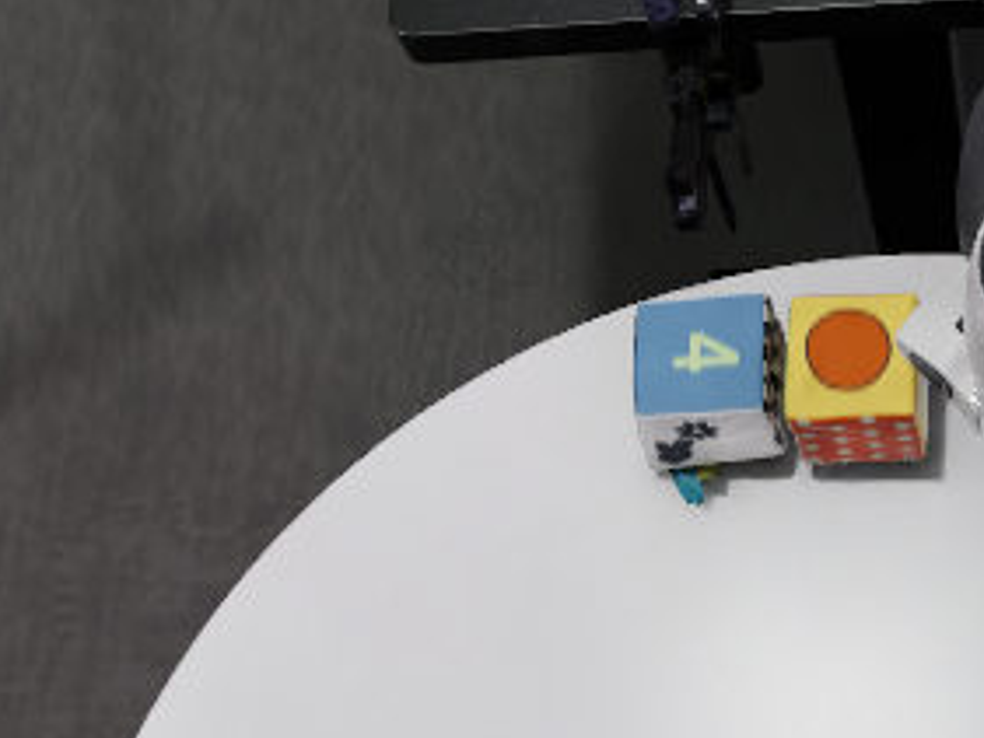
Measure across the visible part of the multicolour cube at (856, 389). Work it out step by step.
Actual size: about 10.0 cm
Opposite edges: (856, 293), (856, 460)
Size in pixels = 460 - 293 = 167 px
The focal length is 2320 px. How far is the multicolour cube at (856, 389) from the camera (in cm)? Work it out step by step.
Depth = focal length * actual size / size in pixels = 2320 * 10.0 / 167 = 138.9 cm
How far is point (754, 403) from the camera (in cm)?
131.2
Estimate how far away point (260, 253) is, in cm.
234.5
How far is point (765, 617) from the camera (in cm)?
135.9
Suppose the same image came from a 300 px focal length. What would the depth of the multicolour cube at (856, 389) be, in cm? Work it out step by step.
Depth = focal length * actual size / size in pixels = 300 * 10.0 / 167 = 18.0 cm
